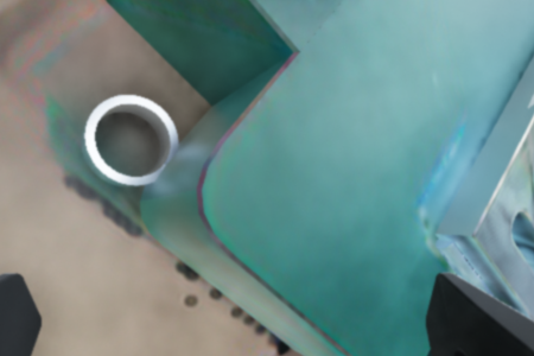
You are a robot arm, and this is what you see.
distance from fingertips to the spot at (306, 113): 4 centimeters
